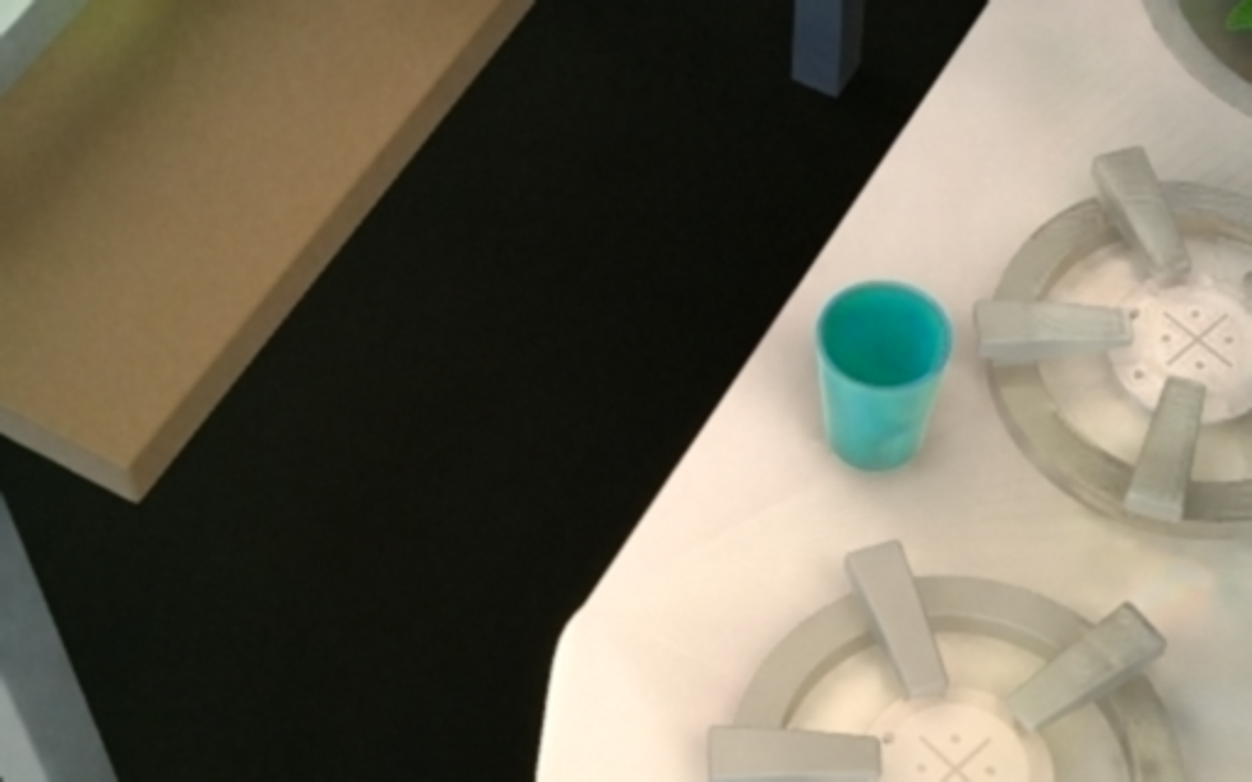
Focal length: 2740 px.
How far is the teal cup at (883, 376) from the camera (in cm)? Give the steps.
True span ≈ 3.6 cm
Endpoints: (819, 376), (941, 376)
Span in the image = 941 - 819 = 122 px
Depth = focal length × true span / span in the image = 2740 × 3.6 / 122 = 80.9 cm
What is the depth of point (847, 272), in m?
0.892
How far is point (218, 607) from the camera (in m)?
1.396
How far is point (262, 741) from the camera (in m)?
1.354
